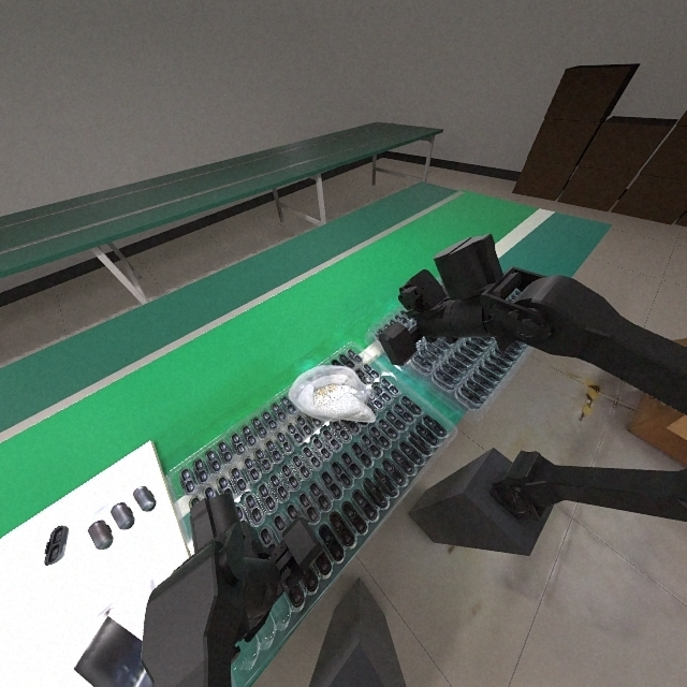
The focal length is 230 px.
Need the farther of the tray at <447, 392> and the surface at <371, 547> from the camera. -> The surface at <371, 547>
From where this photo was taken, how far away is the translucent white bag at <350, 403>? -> Roughly 0.598 m
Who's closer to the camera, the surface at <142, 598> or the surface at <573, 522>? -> The surface at <142, 598>
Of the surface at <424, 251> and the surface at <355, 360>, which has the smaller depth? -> The surface at <355, 360>
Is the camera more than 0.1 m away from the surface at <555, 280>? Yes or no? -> Yes
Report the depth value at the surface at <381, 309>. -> Roughly 0.897 m
